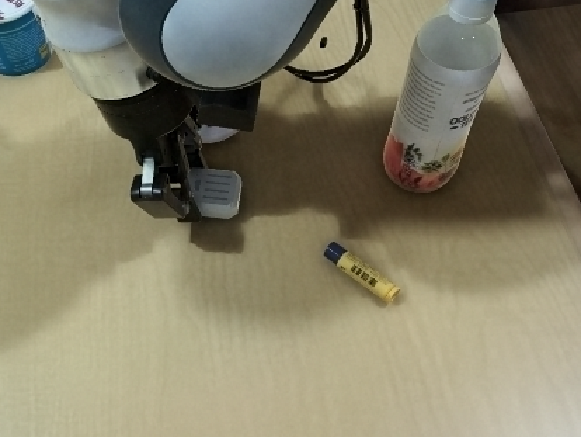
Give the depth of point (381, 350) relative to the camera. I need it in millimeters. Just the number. 596
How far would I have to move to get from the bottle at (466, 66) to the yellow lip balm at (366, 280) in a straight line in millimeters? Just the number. 185
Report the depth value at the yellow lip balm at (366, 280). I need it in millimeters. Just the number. 614
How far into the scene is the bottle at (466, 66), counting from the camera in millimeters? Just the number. 551
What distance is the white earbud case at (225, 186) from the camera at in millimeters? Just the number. 648
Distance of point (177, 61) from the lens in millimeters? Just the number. 359
